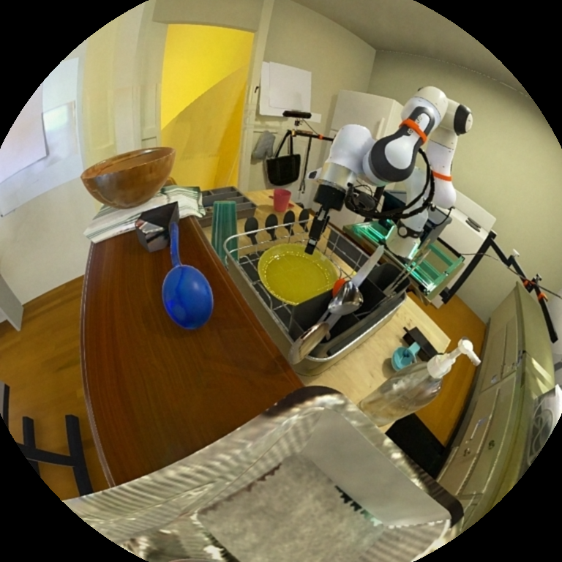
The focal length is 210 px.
From this vantage point, how far off is the metal spoon located at <298, 353>? About 236 mm
Give me the range from the camera to the blue ladle located at <178, 293>. About 238 mm
What's the spatial distance between the blue ladle located at <178, 293> and the clear pump bottle located at <417, 378>? About 320 mm
